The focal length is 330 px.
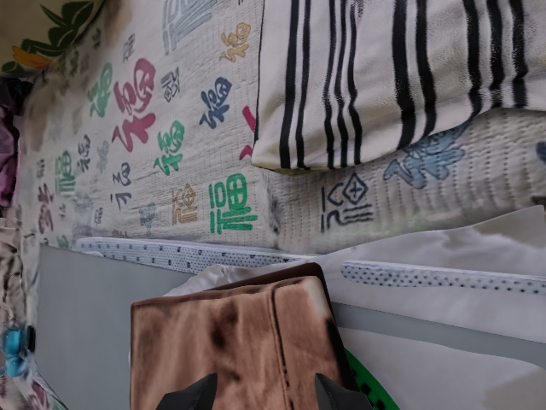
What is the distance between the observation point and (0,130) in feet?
4.213

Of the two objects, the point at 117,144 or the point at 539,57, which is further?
the point at 117,144

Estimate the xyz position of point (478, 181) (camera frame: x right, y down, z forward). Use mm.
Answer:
(169, -19, 270)

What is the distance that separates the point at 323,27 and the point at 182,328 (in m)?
0.388

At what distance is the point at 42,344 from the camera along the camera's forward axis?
102.1cm

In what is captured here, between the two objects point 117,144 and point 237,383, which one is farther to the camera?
point 117,144

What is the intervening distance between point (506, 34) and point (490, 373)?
0.254 m

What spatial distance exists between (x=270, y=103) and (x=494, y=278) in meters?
0.281

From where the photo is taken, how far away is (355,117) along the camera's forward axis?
327 mm

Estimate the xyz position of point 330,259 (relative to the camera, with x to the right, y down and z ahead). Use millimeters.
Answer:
(61, 58, 348)

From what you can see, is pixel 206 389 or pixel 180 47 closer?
pixel 206 389

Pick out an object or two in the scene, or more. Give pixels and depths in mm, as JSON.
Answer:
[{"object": "white dotted mat", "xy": [193, 256], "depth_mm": 515}, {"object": "white crumpled sheet", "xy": [513, 237], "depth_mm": 250}]

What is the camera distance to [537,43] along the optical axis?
0.777 feet

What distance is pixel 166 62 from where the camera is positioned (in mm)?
604

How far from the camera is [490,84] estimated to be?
0.260 meters

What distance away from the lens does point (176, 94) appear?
582 millimetres

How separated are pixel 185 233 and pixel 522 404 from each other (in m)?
0.453

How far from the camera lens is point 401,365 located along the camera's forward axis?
28.8cm
